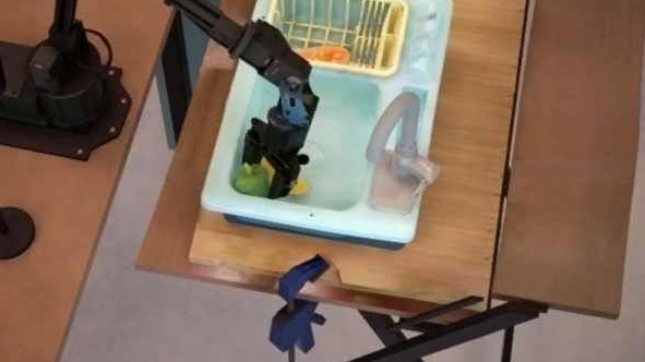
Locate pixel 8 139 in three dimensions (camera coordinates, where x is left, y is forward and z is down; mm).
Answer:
(428, 1616, -57)

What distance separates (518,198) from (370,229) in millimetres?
190

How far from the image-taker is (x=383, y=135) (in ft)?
4.244

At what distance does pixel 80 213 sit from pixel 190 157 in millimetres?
162

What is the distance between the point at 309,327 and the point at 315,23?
1.395ft

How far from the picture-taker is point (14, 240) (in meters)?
1.527

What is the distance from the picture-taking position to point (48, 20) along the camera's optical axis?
1733 millimetres

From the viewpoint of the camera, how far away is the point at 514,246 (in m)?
1.419

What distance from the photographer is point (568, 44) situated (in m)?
1.584

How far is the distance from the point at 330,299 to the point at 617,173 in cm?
39.1

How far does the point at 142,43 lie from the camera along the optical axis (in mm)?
1713

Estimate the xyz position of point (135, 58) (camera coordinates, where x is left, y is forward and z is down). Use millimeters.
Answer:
(267, 1698, -176)

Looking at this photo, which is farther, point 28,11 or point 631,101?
point 28,11

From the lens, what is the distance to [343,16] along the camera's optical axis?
1653 mm

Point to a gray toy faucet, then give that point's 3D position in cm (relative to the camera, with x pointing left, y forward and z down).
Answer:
[410,105], at (-9.8, 131.0, -8.4)

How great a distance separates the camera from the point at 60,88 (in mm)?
1545

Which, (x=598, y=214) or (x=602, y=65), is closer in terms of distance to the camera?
(x=598, y=214)

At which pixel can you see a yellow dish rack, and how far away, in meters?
(390, 39), 1.584 meters

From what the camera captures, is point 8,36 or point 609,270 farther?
point 8,36
